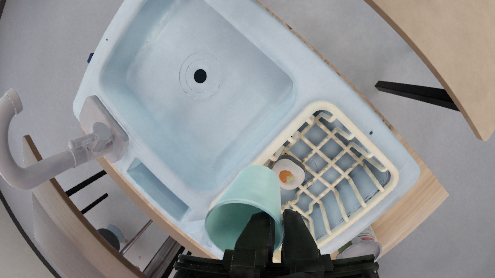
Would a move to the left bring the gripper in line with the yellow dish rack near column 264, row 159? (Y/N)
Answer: Y
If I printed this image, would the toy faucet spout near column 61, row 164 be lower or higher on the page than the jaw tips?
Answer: higher
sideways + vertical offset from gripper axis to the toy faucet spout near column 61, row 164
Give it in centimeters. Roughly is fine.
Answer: 21 centimeters to the left, then 2 centimeters up
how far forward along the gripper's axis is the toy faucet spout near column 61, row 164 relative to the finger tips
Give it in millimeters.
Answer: approx. 13 millimeters
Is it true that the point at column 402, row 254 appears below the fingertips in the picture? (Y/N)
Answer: Y
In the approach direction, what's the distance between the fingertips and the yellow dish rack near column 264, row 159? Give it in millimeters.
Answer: approx. 84 millimeters
